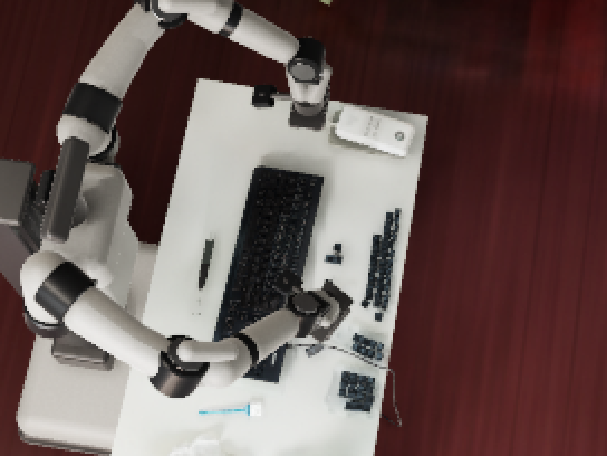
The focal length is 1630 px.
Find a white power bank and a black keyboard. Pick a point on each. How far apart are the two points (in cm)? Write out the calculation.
White power bank: pixel (362, 130), depth ≈ 326.0 cm
Black keyboard: pixel (244, 287), depth ≈ 316.0 cm
Offset across the image ≈ 37.8 cm
Depth offset = 326.0 - 316.0 = 10.0 cm
Total distance = sqrt(offset across the image^2 + depth offset^2) = sqrt(37.8^2 + 10.0^2) = 39.1 cm
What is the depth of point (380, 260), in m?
3.19
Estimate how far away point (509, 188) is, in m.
4.04
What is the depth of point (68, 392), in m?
3.63
